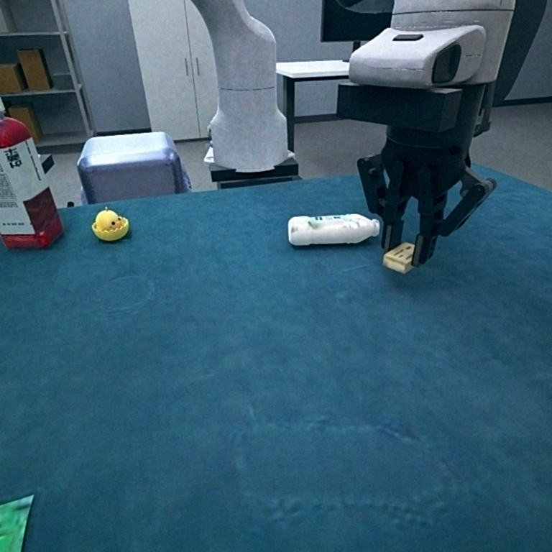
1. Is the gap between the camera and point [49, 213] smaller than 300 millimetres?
nope
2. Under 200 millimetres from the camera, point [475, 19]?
nope
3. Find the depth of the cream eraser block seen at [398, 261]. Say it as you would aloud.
three hundred ninety-nine millimetres
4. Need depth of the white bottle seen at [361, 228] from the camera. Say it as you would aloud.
four hundred ninety-five millimetres
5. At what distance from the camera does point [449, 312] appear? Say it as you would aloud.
three hundred ninety-four millimetres
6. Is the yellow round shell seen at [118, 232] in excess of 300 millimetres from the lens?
yep
